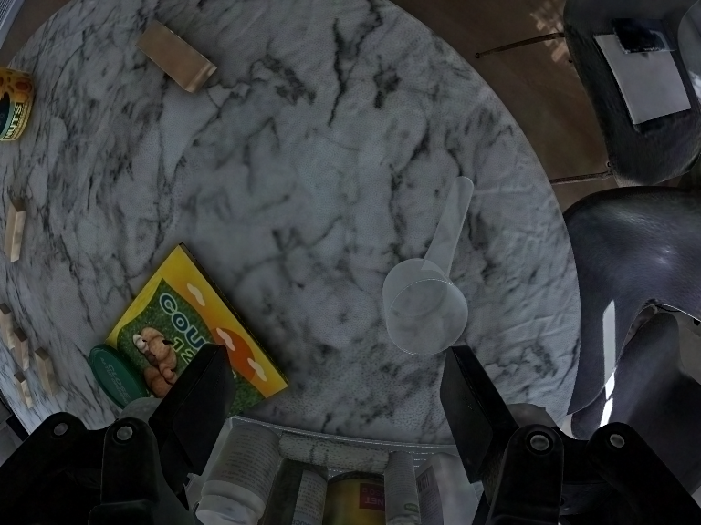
[request] How far is the thin rectangular slab at (652, 99) from the wooden block at (154, 46)? Tell me briefly.
[reply] About 84.0 centimeters.
[request] How far is the dark flat rectangle at (625, 50) from the green round lid at (114, 364)? Tell me briefly.
[reply] About 96.2 centimeters.
[request] How far is the surface at (480, 157) from the measuring cup at (430, 278)? Tell me briefly.
[reply] About 9.3 centimeters.
[request] How far is the surface at (161, 273) from the surface at (72, 370)? Tell me briefly.
[reply] About 24.8 centimeters.
